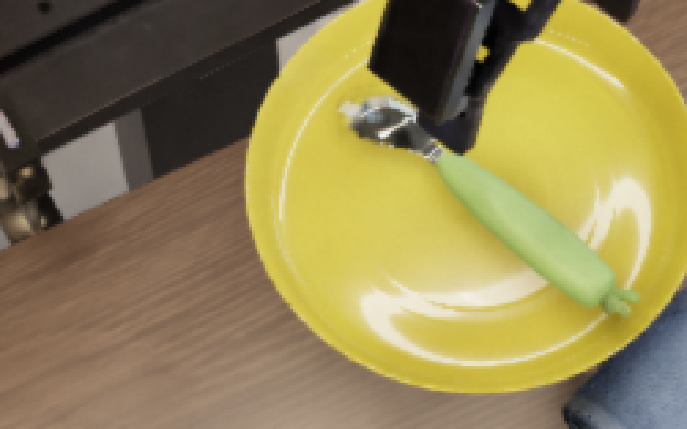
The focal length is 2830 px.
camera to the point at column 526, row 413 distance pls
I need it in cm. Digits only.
118.2
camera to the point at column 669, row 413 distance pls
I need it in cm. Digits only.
115.4
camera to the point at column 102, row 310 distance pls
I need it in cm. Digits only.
120.4
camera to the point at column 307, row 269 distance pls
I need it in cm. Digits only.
113.1
